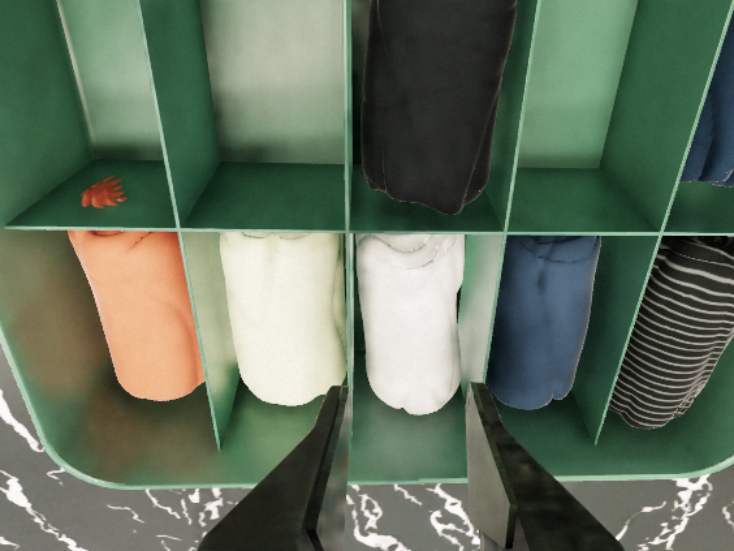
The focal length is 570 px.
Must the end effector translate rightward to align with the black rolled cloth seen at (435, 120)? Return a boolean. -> true
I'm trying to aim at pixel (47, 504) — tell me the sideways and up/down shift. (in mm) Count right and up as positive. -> [-233, -149]
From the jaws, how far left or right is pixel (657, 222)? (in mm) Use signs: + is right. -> 96
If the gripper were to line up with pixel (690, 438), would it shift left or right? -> right
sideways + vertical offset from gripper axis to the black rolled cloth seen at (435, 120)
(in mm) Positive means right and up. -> [10, 98]
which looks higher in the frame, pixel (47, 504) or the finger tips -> the finger tips
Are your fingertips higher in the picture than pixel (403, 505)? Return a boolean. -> true
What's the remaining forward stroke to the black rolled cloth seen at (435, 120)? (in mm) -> 27
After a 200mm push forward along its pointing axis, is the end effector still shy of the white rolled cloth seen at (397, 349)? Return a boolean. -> false
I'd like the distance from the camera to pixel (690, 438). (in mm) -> 275
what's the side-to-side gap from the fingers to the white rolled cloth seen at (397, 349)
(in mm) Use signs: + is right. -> -3
